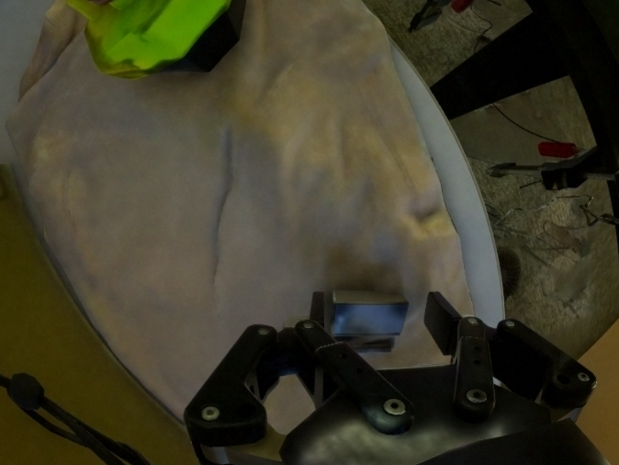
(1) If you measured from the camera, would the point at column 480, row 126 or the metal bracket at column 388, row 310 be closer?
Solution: metal bracket at column 388, row 310
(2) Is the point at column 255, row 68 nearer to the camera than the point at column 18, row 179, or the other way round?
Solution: point at column 255, row 68
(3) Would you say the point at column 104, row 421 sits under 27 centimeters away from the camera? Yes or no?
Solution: yes
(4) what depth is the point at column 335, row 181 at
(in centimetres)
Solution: 16
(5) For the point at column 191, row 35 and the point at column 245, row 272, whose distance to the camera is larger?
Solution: point at column 245, row 272
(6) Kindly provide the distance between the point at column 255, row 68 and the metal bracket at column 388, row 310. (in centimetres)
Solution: 16
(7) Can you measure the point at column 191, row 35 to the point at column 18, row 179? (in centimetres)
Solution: 24
